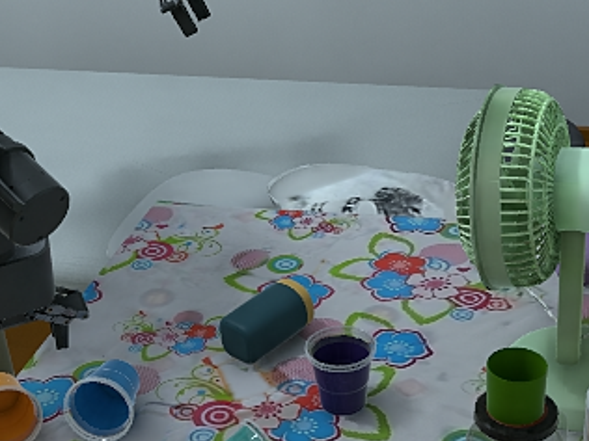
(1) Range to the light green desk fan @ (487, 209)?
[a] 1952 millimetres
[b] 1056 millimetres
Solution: [b]
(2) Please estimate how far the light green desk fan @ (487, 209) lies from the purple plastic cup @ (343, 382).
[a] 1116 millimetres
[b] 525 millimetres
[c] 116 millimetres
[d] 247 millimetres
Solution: [d]
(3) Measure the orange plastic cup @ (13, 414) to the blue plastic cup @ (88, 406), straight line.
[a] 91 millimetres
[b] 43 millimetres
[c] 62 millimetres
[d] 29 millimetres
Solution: [a]
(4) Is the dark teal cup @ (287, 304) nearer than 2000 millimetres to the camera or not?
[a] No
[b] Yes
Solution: [b]
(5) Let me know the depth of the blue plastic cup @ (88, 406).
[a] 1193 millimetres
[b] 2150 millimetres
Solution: [a]
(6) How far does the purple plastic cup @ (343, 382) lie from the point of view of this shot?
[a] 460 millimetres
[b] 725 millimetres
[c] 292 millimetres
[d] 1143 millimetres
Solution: [d]
